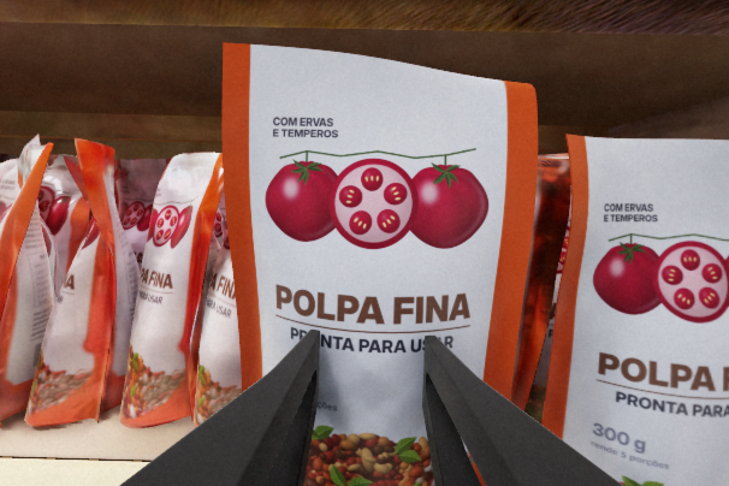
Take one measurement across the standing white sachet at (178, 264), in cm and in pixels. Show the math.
Physical size ≈ 17.8 cm
Edges: (154, 425), (196, 153)
Apparent size = √((196 - 154)² + (425 - 153)²) = 275 px
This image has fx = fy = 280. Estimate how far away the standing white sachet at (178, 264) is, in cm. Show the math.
Distance from the camera = focal length × physical size / apparent size = 280 × 17.8 / 275 = 18.1 cm
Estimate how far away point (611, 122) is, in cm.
68.5
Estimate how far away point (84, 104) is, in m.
0.668
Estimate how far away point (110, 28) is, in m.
0.338
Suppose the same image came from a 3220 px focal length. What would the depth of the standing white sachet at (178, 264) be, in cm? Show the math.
Distance from the camera = focal length × physical size / apparent size = 3220 × 17.8 / 275 = 208.4 cm
